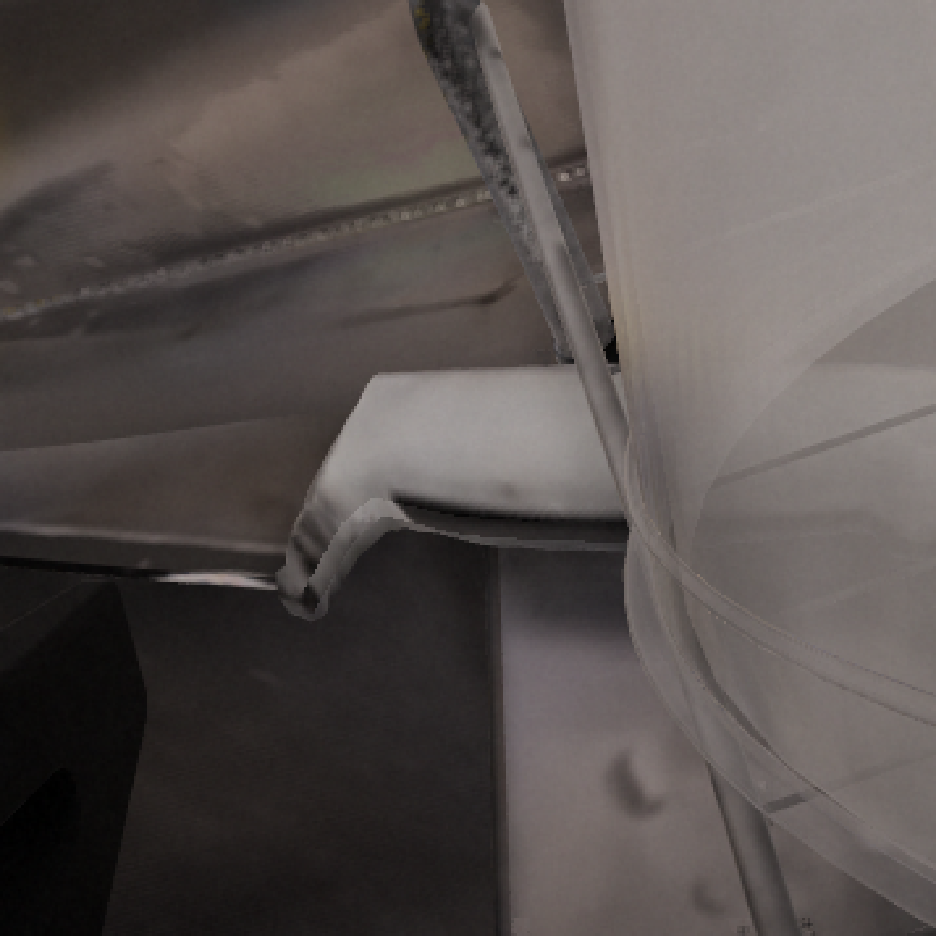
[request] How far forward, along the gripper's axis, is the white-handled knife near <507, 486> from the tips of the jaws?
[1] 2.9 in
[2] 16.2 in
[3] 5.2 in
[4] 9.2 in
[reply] [3]
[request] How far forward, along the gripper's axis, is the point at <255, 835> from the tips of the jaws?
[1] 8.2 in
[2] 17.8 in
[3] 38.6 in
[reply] [1]
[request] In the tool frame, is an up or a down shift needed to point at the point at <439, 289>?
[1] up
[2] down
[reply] [2]
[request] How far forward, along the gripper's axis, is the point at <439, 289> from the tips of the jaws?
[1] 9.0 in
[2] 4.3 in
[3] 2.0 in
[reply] [1]
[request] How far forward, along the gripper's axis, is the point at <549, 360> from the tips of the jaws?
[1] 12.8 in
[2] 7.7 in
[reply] [2]
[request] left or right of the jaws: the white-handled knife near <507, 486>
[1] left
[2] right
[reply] [1]
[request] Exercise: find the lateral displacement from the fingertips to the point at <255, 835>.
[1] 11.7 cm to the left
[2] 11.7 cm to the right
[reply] [1]
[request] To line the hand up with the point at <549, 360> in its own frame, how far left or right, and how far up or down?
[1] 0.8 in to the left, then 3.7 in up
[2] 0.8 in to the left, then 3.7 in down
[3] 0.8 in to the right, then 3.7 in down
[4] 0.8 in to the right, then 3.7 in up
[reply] [2]
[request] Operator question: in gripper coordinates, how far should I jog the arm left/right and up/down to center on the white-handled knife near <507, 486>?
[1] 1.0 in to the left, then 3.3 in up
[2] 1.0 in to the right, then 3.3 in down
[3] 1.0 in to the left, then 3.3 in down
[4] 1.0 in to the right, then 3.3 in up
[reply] [3]
